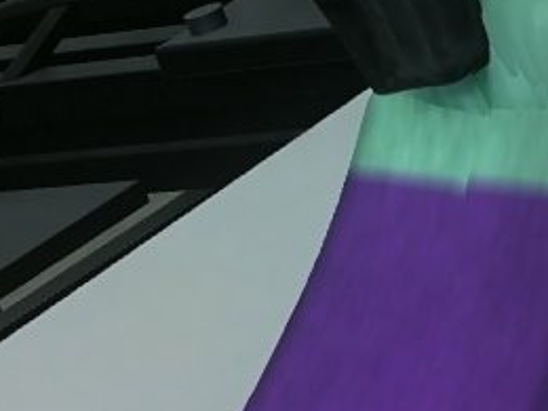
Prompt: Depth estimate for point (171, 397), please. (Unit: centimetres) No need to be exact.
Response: 73 centimeters

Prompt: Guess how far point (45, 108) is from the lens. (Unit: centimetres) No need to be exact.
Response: 104 centimeters

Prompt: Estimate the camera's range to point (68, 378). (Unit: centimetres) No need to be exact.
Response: 76 centimeters

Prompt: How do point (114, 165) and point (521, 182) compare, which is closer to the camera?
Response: point (521, 182)

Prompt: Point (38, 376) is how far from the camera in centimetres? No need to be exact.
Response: 76 centimeters

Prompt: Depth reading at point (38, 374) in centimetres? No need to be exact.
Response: 77 centimeters

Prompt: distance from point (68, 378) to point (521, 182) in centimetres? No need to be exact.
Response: 22 centimeters

